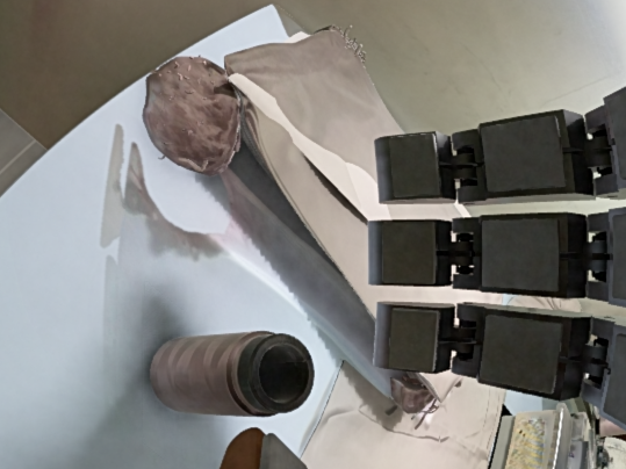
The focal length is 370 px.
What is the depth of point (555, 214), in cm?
10.2
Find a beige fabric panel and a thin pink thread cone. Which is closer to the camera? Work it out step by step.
Beige fabric panel: at (362, 196), depth ≈ 26.6 cm
Thin pink thread cone: at (193, 377), depth ≈ 15.5 cm
Comparison: 15.5 < 26.6
Closer: thin pink thread cone
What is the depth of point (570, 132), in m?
0.09
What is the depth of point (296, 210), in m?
0.25
